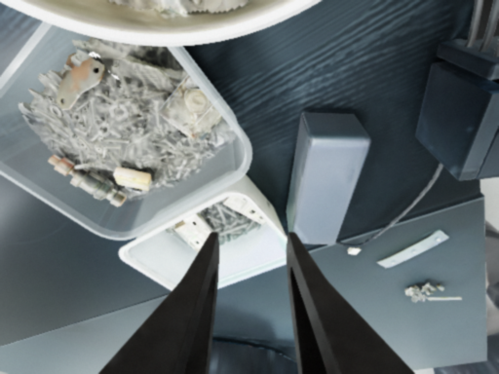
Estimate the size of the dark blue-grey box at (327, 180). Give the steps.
Physical span ~ 13.2 cm
Edge pixels: (317, 244), (338, 114)
Span in pixels = sqrt((338 - 317)**2 + (244 - 114)**2) = 132 px
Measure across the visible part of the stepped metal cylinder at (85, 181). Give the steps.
Physical span ~ 1.8 cm
Edge pixels: (82, 188), (91, 171)
Span in pixels = sqrt((91 - 82)**2 + (188 - 171)**2) = 19 px
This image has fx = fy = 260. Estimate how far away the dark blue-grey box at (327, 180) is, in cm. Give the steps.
Depth = focal length * physical span / span in pixels = 260 * 13.2 / 132 = 26.0 cm
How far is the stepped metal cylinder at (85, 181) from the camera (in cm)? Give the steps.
Depth = focal length * physical span / span in pixels = 260 * 1.8 / 19 = 24.6 cm
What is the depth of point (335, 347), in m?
0.06
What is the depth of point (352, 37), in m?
0.20
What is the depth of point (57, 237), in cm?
36.0
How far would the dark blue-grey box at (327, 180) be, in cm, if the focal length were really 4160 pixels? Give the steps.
Depth = focal length * physical span / span in pixels = 4160 * 13.2 / 132 = 416.0 cm
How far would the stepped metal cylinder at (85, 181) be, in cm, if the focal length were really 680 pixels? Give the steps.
Depth = focal length * physical span / span in pixels = 680 * 1.8 / 19 = 64.4 cm
